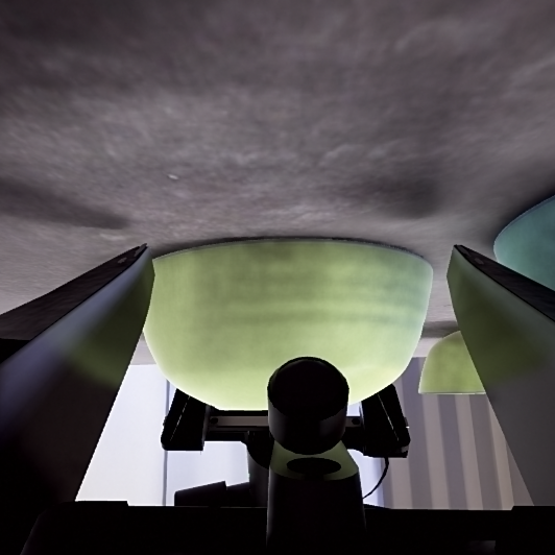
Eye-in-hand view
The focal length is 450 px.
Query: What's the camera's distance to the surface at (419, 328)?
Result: The depth is 18.1 centimeters.
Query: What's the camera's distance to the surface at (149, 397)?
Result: The depth is 135.6 centimeters.
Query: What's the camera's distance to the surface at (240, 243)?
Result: The depth is 14.9 centimeters.
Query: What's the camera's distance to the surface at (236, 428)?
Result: The depth is 32.1 centimeters.
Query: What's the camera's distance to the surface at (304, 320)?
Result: The depth is 14.9 centimeters.
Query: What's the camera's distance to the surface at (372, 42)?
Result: The depth is 6.6 centimeters.
